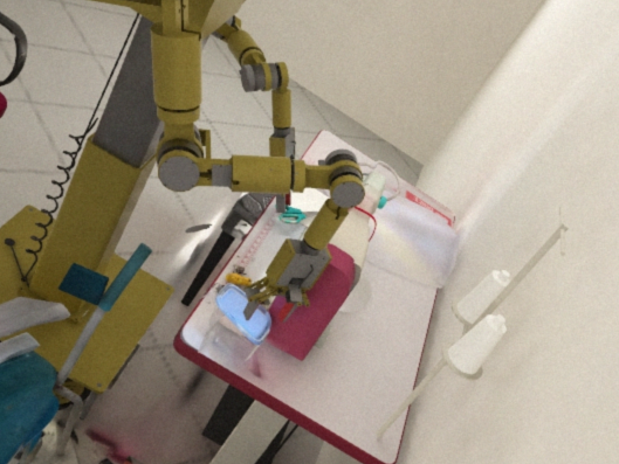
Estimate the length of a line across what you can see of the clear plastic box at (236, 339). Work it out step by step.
True size ≈ 12.6 cm
Edges: (210, 314), (251, 354)
Size in pixels = √((251 − 210)² + (354 − 314)²) = 57 px
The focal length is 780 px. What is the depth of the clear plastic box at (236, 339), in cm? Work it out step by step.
Distance from the camera = focal length × true size ÷ size in pixels = 780 × 12.6 ÷ 57 = 172.4 cm
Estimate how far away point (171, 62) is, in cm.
127.5
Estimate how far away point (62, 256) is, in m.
2.003
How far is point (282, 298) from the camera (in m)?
1.684
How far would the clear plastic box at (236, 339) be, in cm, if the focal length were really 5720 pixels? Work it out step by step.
Distance from the camera = focal length × true size ÷ size in pixels = 5720 × 12.6 ÷ 57 = 1264.4 cm
